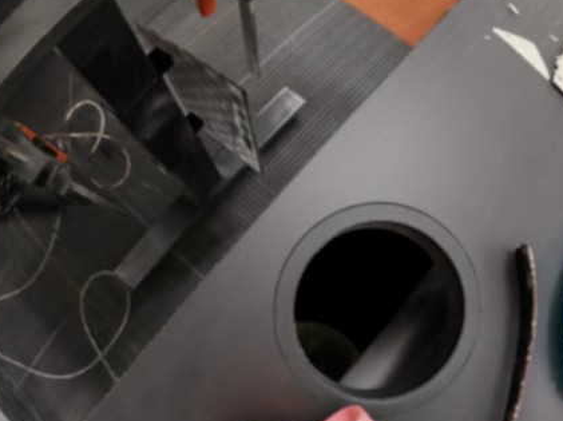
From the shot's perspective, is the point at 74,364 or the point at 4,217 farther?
the point at 4,217

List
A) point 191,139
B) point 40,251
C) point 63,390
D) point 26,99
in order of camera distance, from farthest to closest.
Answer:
point 26,99
point 40,251
point 63,390
point 191,139

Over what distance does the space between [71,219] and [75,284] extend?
0.573 feet

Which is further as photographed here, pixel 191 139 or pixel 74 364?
pixel 74 364

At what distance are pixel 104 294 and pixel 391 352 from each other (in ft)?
2.742

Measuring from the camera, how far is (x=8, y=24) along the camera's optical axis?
16.4cm

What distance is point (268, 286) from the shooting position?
0.146m

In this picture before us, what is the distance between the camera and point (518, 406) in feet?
0.391

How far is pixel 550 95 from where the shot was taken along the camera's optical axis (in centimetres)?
16.6

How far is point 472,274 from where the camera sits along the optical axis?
146mm

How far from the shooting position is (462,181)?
6.09 inches

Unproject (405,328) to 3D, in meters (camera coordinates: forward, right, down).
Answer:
(0.240, 0.084, 0.078)

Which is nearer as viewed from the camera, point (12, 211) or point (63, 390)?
point (63, 390)

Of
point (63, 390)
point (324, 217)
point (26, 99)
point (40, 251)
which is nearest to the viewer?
point (324, 217)

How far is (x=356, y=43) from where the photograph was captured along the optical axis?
40.23 inches

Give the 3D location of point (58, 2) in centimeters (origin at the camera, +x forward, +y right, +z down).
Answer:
(16.6, -12.2, -11.9)

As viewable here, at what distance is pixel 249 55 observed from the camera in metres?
0.355

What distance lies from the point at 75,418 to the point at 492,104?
3.580ft

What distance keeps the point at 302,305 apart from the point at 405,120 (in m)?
0.232

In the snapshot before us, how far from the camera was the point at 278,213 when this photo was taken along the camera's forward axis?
15.2cm

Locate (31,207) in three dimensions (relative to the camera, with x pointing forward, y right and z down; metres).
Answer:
(0.925, -0.707, -0.023)

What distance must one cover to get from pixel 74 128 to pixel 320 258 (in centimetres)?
92.4

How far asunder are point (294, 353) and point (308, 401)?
21 mm
